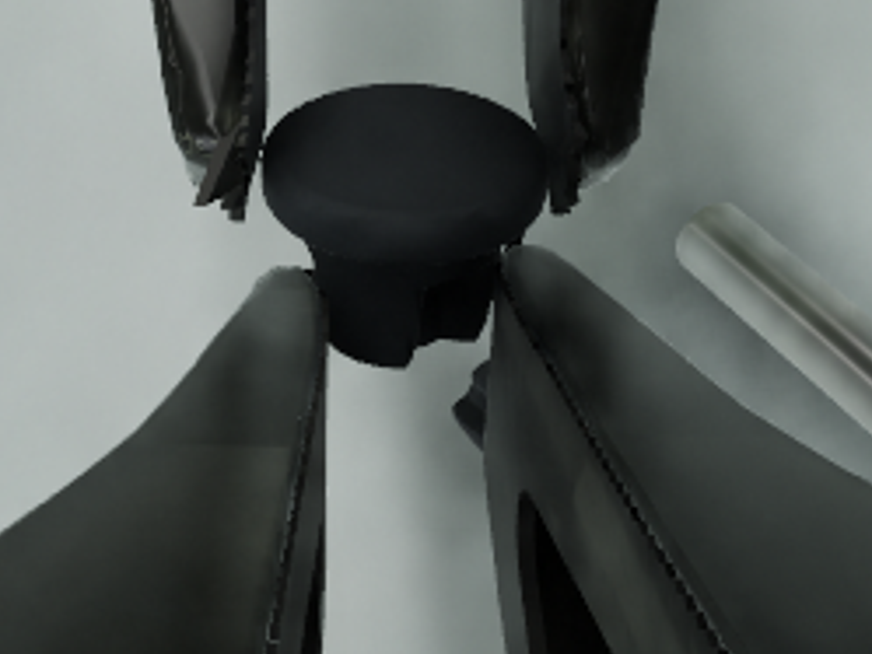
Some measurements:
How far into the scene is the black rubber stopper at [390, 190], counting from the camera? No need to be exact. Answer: 0.09 meters.
